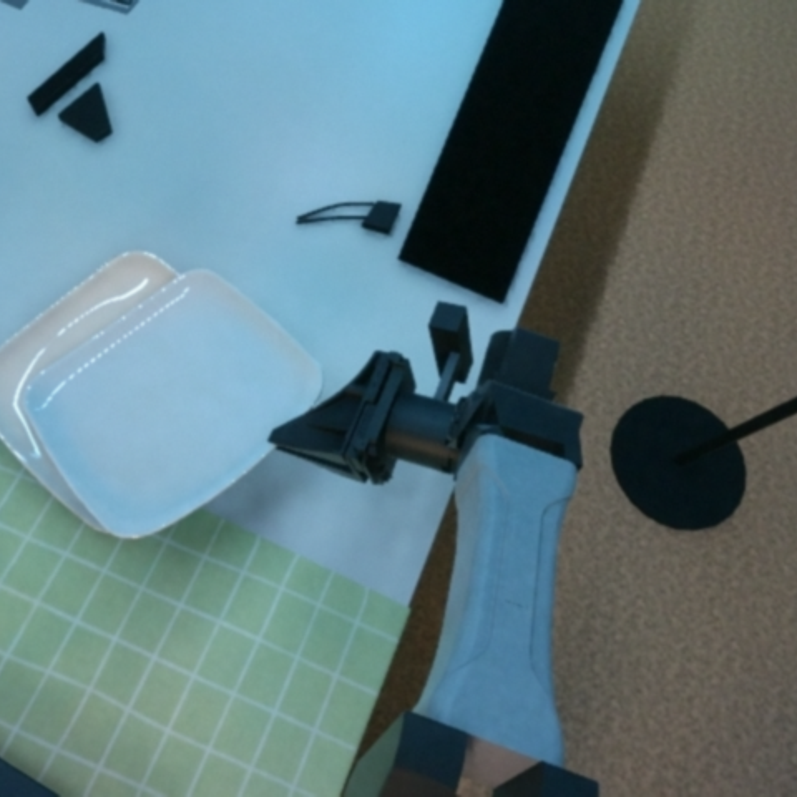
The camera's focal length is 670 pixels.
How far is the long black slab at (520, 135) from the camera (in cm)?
85.5
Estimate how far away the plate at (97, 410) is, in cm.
61.2
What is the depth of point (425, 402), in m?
0.54
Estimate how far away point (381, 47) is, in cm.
89.9
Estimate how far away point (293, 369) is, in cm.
62.4
